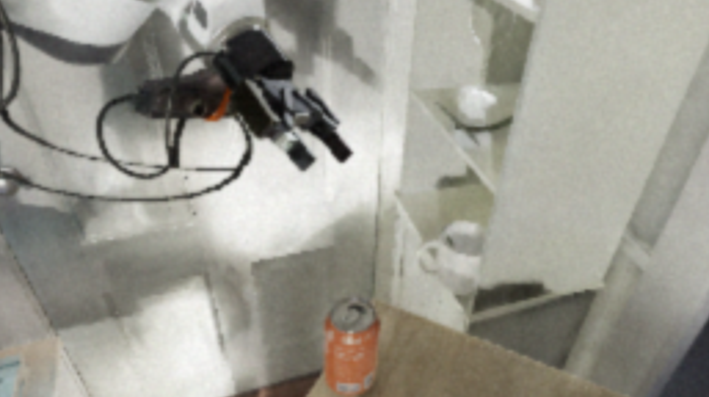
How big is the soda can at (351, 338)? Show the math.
True size ≈ 12.5 cm
Endpoints: (351, 297), (351, 396)
Apparent size = 396 - 297 = 99 px
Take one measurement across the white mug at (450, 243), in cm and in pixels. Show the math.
True size ≈ 11.8 cm
Endpoints: (441, 286), (456, 220)
Apparent size = √((456 - 441)² + (286 - 220)²) = 68 px
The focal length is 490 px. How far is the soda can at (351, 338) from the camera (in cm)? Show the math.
Depth = focal length × true size / apparent size = 490 × 12.5 / 99 = 61.9 cm
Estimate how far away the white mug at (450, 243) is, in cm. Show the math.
Depth = focal length × true size / apparent size = 490 × 11.8 / 68 = 85.0 cm
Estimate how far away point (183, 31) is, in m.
0.535
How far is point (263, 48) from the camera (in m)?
0.530
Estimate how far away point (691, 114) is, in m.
0.777
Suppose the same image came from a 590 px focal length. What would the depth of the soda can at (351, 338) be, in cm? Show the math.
Depth = focal length × true size / apparent size = 590 × 12.5 / 99 = 74.5 cm
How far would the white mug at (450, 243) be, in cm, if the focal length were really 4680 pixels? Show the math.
Depth = focal length × true size / apparent size = 4680 × 11.8 / 68 = 812.1 cm
